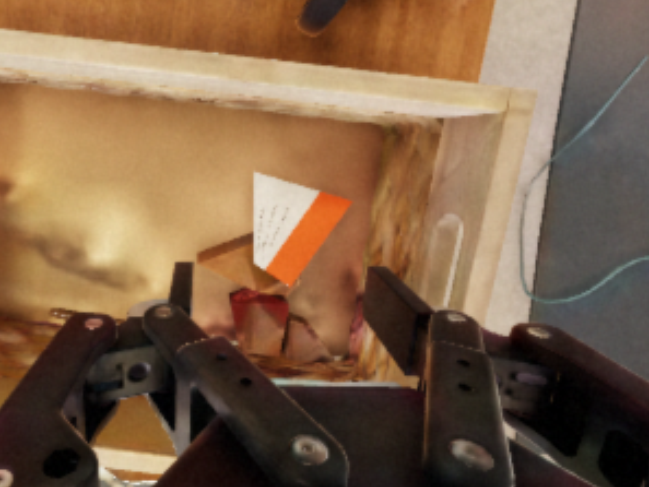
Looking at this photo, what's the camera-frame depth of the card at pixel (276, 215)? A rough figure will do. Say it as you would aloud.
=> Twenty-eight centimetres.
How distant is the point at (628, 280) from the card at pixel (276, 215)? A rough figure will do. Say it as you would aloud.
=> One hundred thirty-seven centimetres.
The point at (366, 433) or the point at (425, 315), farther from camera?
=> The point at (425, 315).
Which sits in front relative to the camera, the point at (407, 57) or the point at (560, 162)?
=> The point at (407, 57).
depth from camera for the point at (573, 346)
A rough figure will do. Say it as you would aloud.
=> Thirteen centimetres.
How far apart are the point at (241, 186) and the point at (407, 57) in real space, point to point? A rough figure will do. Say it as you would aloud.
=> Fourteen centimetres.
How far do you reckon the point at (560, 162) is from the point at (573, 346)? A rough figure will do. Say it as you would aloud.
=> One hundred twenty-six centimetres.
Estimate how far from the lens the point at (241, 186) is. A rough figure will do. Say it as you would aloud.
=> Twenty-eight centimetres.
